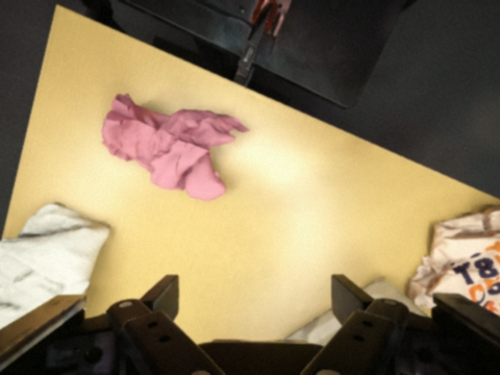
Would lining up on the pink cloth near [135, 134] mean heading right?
no
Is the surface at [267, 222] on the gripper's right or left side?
Right, as far as I can tell.
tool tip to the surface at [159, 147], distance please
The surface at [159, 147] is 24.1 centimeters away.
